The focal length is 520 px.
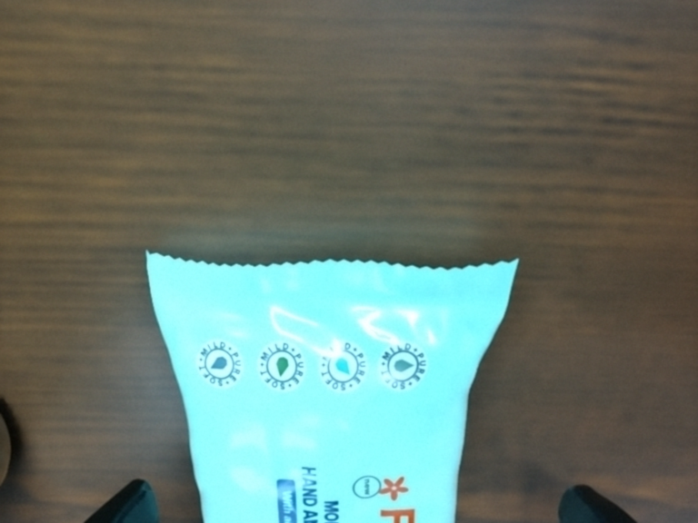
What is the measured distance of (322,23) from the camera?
0.346ft

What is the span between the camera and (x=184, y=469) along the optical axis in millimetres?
158

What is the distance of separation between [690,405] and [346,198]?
0.12 meters

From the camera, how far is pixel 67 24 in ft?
0.34

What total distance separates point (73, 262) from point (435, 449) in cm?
9.8

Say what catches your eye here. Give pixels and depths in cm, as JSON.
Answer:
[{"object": "light blue packet", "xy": [331, 362], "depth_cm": 11.5}]

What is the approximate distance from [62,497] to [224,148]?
125mm

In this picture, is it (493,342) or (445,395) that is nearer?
(445,395)

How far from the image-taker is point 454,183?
12.0cm

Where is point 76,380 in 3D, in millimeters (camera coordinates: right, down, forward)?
(-75, 33, 143)

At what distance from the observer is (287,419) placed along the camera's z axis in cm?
11.8

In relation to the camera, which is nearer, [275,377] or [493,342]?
[275,377]

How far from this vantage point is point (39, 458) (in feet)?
0.51

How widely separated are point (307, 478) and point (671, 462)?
0.368 feet

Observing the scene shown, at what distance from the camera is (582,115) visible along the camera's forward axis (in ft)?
0.37

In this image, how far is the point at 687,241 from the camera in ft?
0.41

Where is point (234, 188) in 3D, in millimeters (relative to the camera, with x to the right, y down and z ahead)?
(-26, -17, 120)
